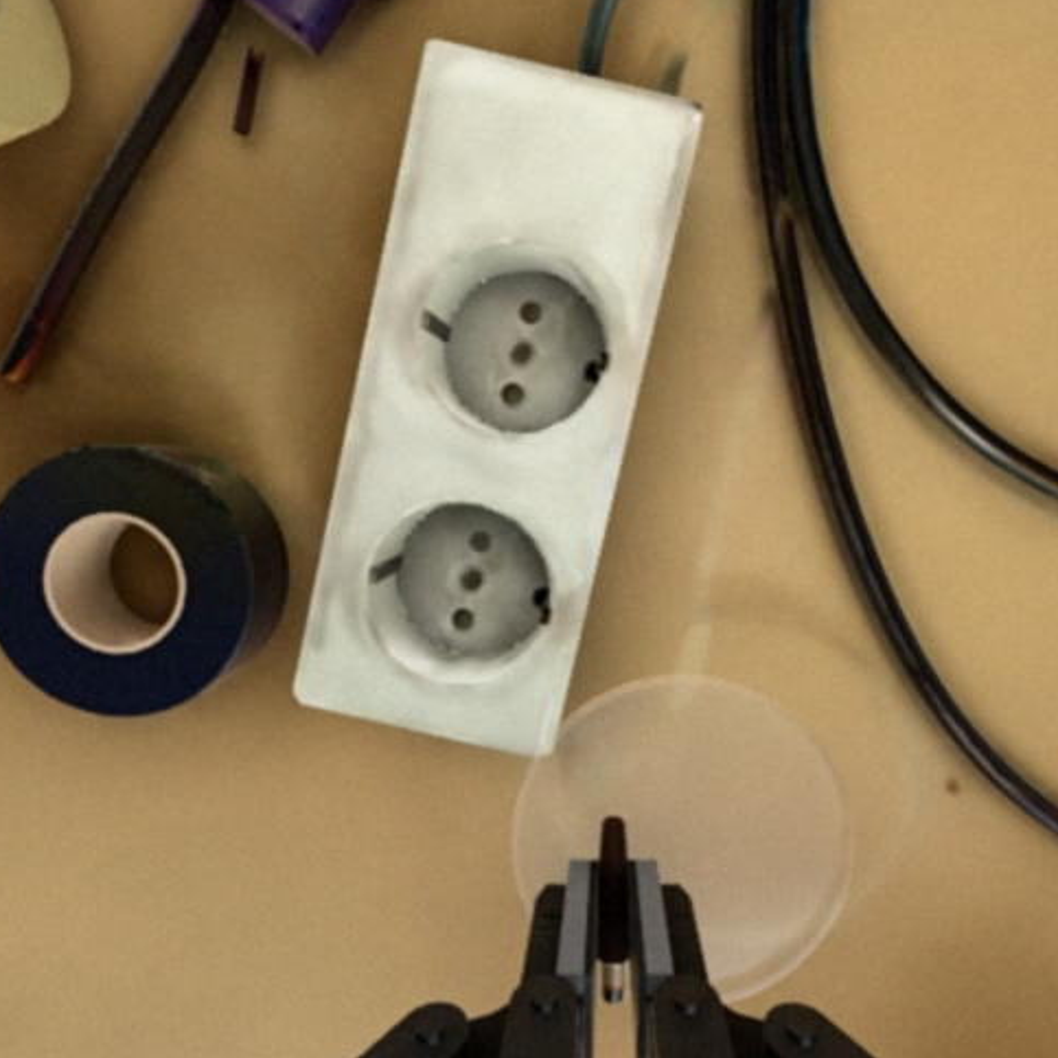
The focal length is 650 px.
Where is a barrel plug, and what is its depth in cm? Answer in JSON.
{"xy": [618, 921], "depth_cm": 15.1}
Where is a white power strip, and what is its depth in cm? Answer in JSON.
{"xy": [524, 163], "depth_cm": 13.0}
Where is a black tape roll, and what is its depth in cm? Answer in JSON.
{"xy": [224, 526], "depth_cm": 15.9}
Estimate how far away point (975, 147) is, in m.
0.17
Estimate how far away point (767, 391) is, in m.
0.17
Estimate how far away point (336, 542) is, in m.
0.14
